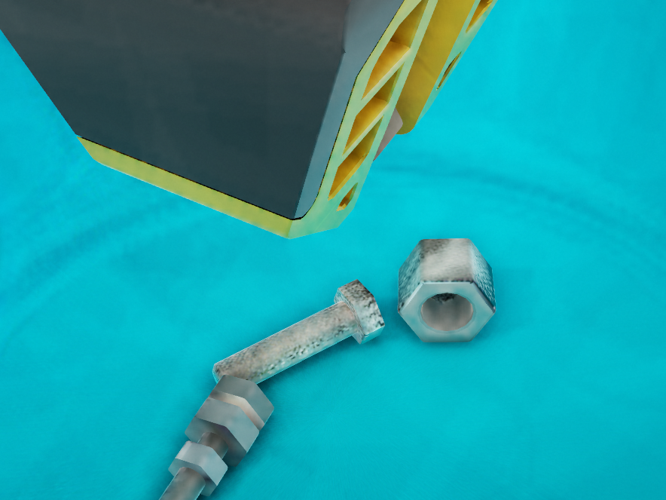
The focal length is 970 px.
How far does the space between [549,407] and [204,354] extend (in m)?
0.081

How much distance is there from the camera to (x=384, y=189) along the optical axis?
0.279m

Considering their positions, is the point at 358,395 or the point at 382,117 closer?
the point at 382,117

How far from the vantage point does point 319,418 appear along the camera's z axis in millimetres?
212

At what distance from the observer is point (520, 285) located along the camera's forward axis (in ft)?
0.795

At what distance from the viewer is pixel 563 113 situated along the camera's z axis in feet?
0.867

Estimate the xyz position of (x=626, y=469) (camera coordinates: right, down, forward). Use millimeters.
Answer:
(59, 44, 195)

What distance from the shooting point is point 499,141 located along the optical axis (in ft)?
0.904

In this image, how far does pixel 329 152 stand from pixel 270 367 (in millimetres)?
113

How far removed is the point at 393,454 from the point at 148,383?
61 mm

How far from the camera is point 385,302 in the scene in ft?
0.791

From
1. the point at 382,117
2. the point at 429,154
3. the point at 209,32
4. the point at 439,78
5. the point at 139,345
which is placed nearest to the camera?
the point at 209,32

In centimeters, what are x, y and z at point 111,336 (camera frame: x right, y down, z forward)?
(-5.5, 2.1, 23.9)

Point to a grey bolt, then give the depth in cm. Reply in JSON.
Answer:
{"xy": [244, 403], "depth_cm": 20.2}

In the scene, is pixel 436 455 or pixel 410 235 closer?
pixel 436 455

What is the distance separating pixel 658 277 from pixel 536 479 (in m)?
0.071

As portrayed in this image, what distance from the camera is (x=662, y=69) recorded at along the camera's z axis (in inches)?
9.56

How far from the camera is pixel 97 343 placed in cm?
23.7
